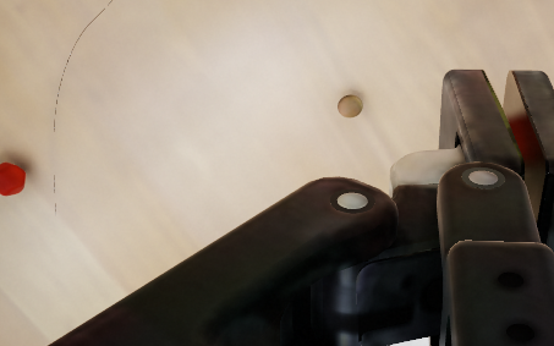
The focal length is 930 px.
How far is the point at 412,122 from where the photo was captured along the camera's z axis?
210 mm

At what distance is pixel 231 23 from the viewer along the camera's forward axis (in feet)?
0.658

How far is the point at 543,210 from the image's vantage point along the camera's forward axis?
13.5cm

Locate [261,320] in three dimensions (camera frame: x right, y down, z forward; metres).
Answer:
(-0.002, 0.017, 0.105)

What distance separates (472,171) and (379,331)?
0.025 metres

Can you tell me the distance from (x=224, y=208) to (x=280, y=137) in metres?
0.024

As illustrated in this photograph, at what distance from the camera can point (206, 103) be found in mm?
210

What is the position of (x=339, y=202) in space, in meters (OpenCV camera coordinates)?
(0.008, 0.004, 0.119)

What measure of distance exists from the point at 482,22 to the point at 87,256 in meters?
0.110

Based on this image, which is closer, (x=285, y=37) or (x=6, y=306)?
(x=285, y=37)

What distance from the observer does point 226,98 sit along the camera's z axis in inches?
8.24

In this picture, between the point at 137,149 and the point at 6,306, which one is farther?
the point at 6,306

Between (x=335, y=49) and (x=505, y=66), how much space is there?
38 millimetres

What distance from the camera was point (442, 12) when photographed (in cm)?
19.7

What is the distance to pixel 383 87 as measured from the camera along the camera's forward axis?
0.206 meters

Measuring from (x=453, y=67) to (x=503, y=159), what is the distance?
7.3 cm

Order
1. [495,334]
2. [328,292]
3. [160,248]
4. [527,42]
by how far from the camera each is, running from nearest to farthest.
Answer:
1. [495,334]
2. [328,292]
3. [527,42]
4. [160,248]

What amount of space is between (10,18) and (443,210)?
12.1 centimetres

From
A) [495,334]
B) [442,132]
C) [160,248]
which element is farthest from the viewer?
[160,248]

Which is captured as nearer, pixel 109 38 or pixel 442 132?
pixel 442 132

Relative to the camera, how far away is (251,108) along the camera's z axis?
0.690 ft

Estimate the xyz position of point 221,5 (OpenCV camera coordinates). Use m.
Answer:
(-0.012, -0.036, 0.199)

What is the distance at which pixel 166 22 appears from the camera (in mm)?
201
